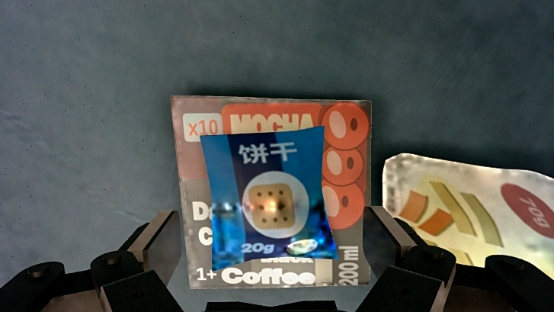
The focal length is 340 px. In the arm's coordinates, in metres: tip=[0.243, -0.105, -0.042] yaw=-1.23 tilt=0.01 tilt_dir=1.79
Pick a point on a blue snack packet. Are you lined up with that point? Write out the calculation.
Blue snack packet: pixel (249, 201)
Where the gripper would land: (271, 193)
Gap right in the picture: about -0.012 m
Gap up in the picture: about -0.004 m
Picture right, in the arm's axes = (cos(yaw), sin(yaw)) = (cos(-1.23), sin(-1.23)) = (0.334, -0.942)
Picture up, in the arm's axes = (-sin(yaw), cos(yaw)) = (0.942, 0.334)
Move = gap right * picture right + gap up * picture up = -0.012 * (0.334, -0.942) + (-0.004) * (0.942, 0.334) = (-0.008, 0.010) m
Goal = tip + move = (0.243, -0.105) + (-0.008, 0.010) = (0.235, -0.095) m
Length of the move = sqrt((-0.008)^2 + 0.010^2) = 0.013 m
Lined up (within 0.02 m)? 0.013 < 0.02, so yes
